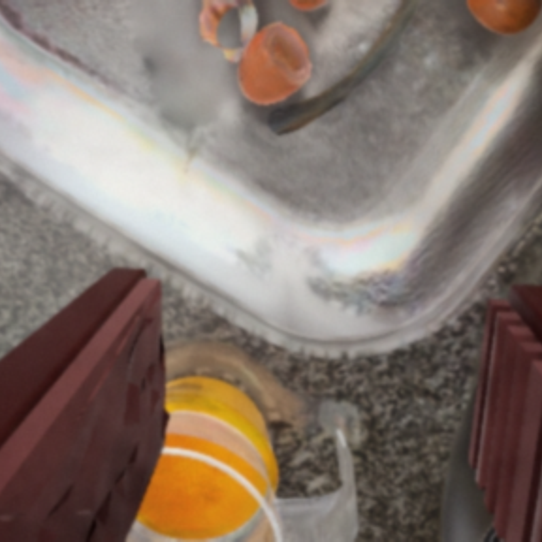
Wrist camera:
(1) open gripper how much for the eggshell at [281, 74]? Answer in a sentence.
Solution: It measures about 54 mm.
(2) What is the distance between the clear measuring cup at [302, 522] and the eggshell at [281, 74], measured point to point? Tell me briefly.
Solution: Straight line: 263 mm.
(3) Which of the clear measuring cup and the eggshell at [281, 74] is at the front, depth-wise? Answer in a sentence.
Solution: I'd say the clear measuring cup.
